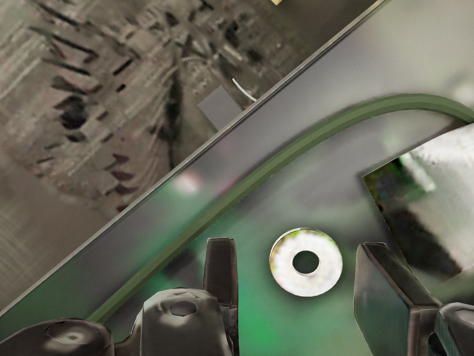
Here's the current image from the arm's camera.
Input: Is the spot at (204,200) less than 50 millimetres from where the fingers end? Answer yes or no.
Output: yes
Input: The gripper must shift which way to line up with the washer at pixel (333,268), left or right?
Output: Right, no doubt.
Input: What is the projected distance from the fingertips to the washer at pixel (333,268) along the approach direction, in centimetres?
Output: Close to 1.4 centimetres.
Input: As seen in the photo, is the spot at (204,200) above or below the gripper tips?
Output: The spot at (204,200) appears above the gripper tips in the photo.
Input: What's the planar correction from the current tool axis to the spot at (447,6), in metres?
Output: Move 0.041 metres to the right and 0.071 metres up.
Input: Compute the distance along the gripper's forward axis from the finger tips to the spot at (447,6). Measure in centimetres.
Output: The spot at (447,6): 1.5 centimetres.
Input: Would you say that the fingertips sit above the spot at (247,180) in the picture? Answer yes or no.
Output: No.
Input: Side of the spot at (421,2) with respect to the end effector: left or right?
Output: I'm going with right.
